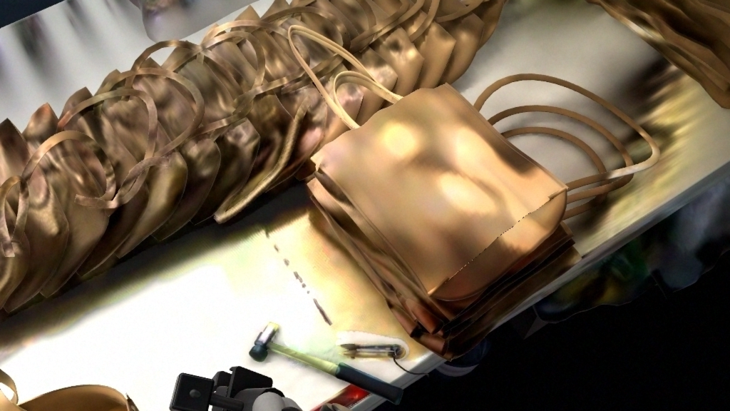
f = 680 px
Give me the range from the camera to the tan leather bag at (x=464, y=200).
42.4 in, roughly.
Give the depth of the brown bag at (x=82, y=187) relative to the camera.
I'd estimate 48.2 in.
Tell me the distance from the camera to the spot at (x=490, y=206).
Close to 42.0 in.
